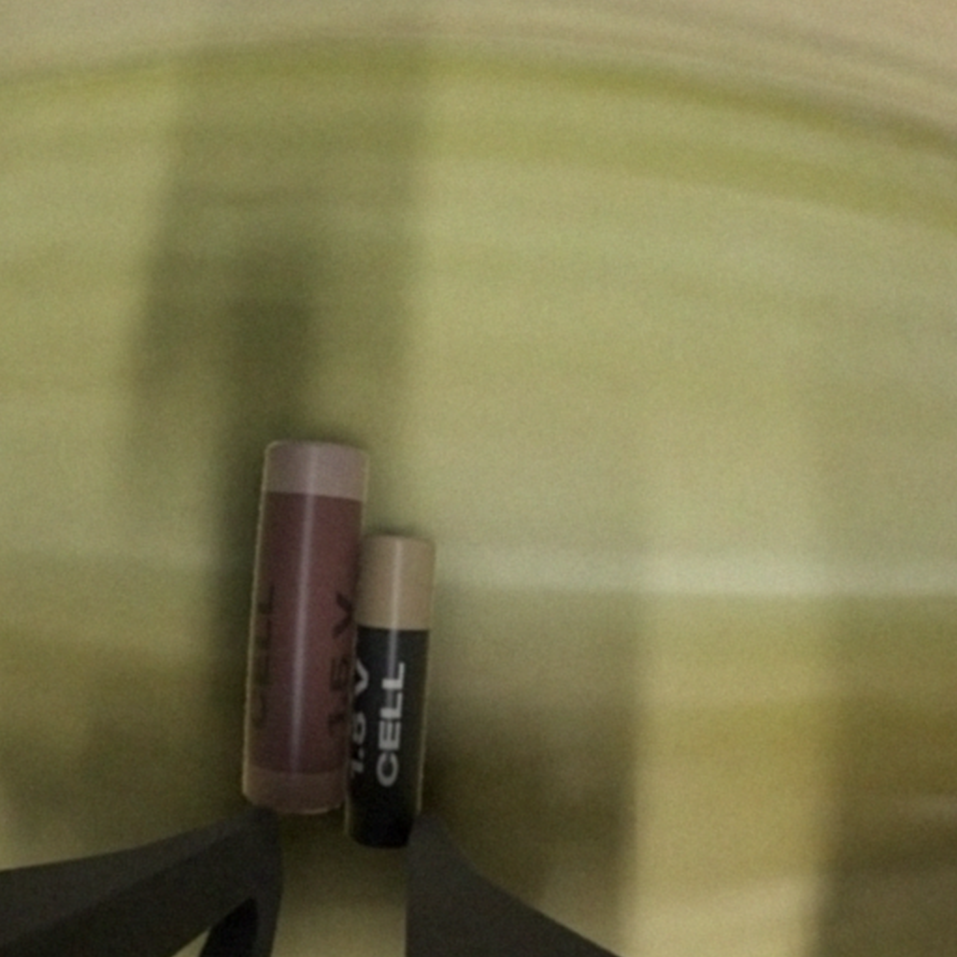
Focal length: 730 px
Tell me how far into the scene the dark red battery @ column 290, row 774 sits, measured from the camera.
~8.7 cm
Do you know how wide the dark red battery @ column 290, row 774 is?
~1.4 cm
